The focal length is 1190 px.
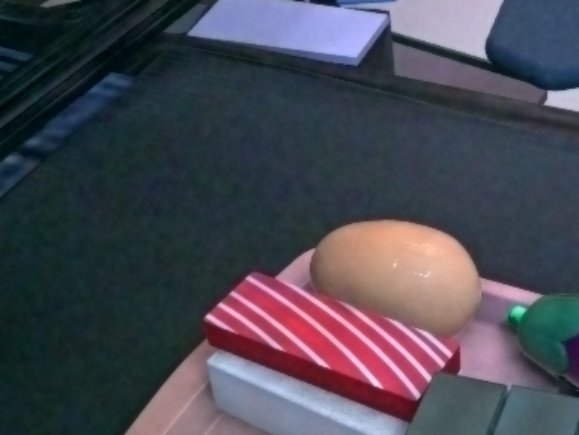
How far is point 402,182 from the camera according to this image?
0.480 metres

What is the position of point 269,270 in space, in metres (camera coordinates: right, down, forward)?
(-0.007, 0.020, 0.447)

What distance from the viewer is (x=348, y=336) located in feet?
1.178

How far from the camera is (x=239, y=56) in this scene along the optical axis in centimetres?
58.0

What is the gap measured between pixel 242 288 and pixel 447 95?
0.610 feet

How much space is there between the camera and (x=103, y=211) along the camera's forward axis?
491 millimetres

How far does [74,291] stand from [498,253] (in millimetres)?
157

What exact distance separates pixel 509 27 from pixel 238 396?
1.973 ft

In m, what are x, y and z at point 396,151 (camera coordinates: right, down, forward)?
(0.045, -0.028, 0.498)

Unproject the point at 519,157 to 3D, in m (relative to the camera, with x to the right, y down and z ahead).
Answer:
(0.095, -0.025, 0.483)

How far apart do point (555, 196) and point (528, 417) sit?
0.159 metres

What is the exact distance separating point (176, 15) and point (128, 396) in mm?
265

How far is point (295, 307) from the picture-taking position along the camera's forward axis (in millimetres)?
373

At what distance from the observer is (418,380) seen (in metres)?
0.340

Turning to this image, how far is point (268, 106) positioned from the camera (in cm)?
53.9

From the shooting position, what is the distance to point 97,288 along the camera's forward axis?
0.453m

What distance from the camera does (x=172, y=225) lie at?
0.478 metres

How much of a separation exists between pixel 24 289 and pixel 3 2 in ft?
0.800
